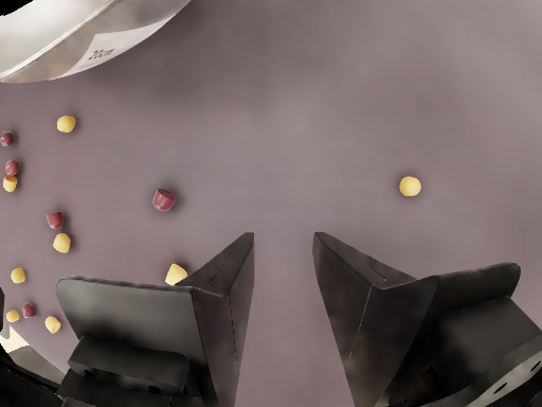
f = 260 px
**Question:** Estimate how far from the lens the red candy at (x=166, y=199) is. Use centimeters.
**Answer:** About 14.9 centimetres.

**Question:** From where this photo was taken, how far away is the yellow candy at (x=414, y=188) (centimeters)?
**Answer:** It's roughly 15.3 centimetres from the lens.

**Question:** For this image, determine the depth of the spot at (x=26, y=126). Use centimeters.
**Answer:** Somewhere near 15.2 centimetres.

